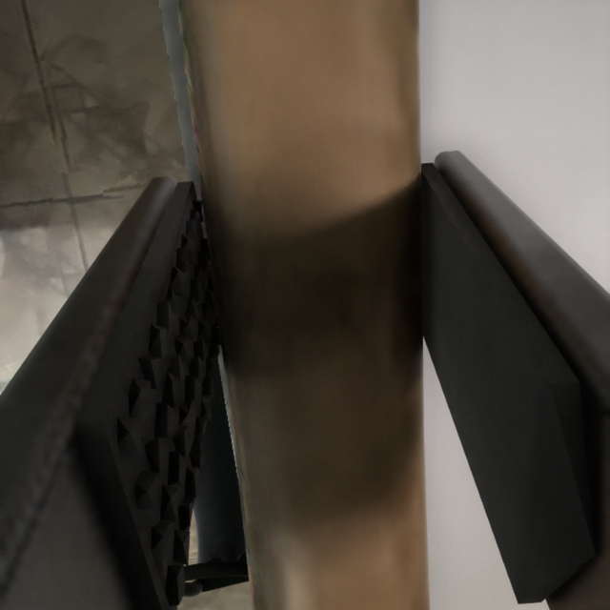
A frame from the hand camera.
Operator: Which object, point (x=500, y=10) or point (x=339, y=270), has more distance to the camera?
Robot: Point (x=500, y=10)
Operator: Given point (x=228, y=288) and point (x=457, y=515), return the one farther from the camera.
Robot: Point (x=457, y=515)
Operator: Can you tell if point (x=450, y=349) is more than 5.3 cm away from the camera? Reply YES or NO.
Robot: YES
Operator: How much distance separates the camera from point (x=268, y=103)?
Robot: 7.1 cm
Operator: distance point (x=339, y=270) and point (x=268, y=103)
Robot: 2.1 cm
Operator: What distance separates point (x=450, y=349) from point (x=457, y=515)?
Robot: 7.2 cm
